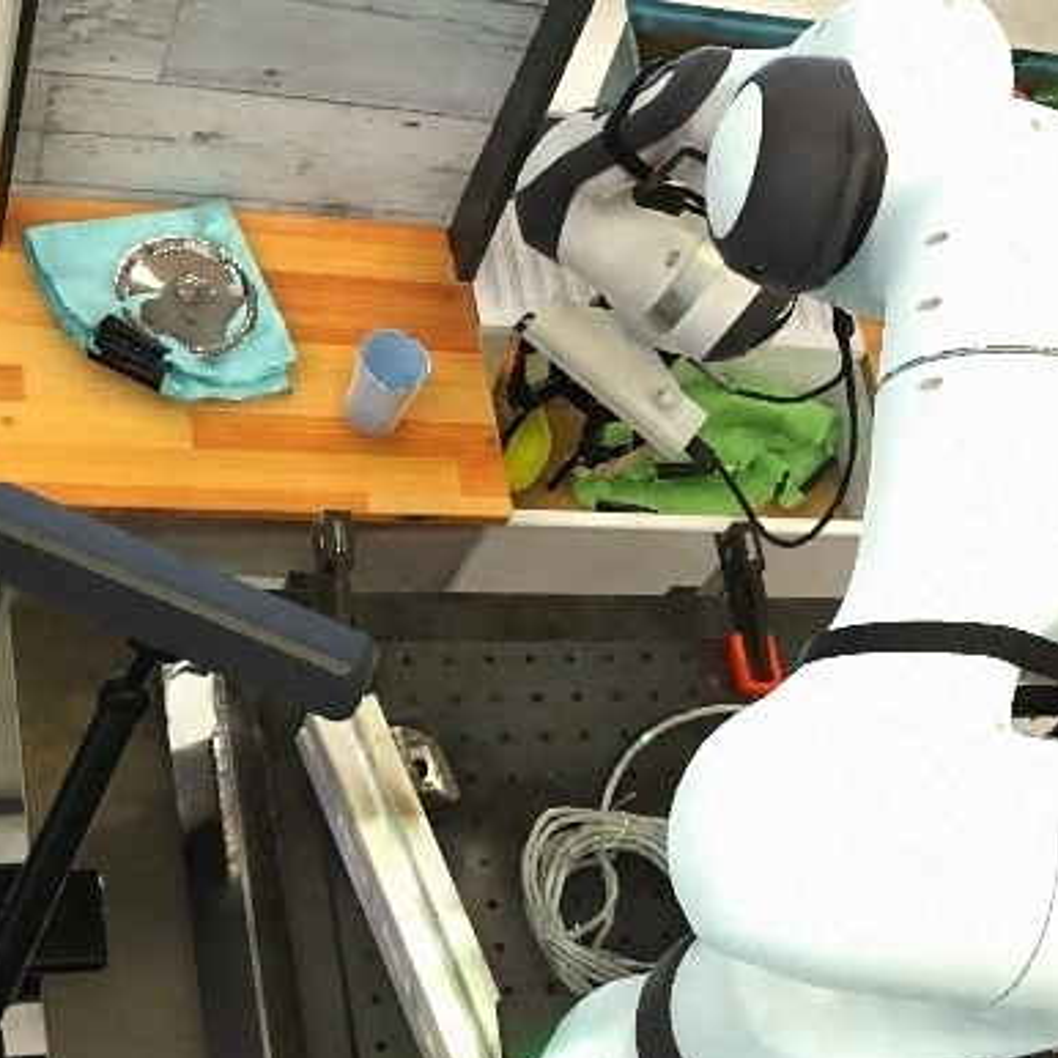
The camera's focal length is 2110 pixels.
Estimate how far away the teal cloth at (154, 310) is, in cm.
147.3
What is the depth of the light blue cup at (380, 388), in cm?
146.5
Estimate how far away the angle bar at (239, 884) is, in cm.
113.0
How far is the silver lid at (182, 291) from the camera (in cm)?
140.2
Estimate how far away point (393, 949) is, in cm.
113.0
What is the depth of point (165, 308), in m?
1.441
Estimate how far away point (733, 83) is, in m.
1.117
